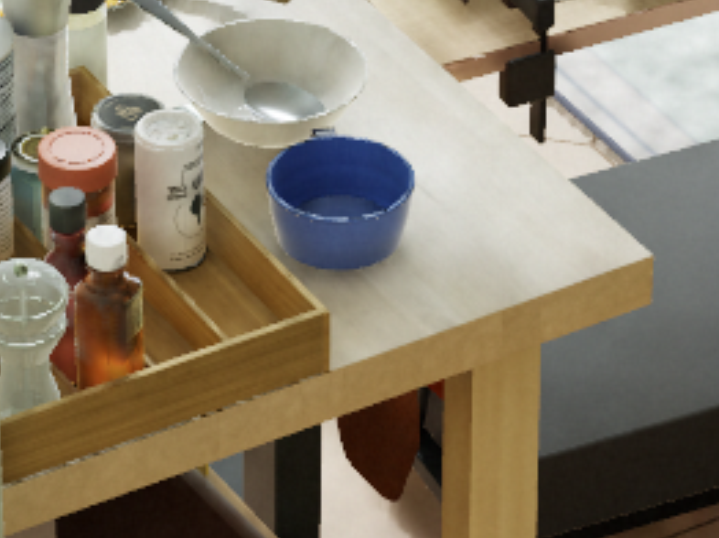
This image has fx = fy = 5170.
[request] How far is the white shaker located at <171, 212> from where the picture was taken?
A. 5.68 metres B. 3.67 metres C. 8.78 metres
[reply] B. 3.67 metres
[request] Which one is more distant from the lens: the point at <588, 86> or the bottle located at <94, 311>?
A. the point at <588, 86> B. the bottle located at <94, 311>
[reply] A. the point at <588, 86>
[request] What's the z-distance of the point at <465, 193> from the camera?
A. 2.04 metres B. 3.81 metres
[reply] B. 3.81 metres
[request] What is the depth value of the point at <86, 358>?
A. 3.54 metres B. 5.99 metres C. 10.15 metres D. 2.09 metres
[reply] A. 3.54 metres
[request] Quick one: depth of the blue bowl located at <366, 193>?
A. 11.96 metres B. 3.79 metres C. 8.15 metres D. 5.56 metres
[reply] B. 3.79 metres
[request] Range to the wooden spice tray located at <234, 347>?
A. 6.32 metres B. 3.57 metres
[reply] B. 3.57 metres
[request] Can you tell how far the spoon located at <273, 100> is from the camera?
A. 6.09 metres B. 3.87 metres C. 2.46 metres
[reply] B. 3.87 metres
